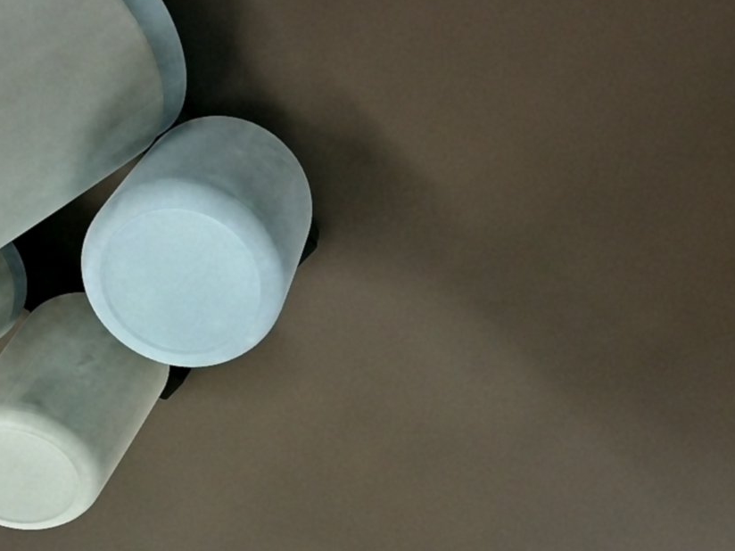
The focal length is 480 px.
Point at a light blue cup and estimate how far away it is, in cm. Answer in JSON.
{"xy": [202, 224], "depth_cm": 12.5}
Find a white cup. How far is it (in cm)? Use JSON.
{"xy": [59, 439], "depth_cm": 16.7}
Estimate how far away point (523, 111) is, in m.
0.216
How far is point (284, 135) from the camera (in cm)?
22.6
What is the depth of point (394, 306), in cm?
26.5
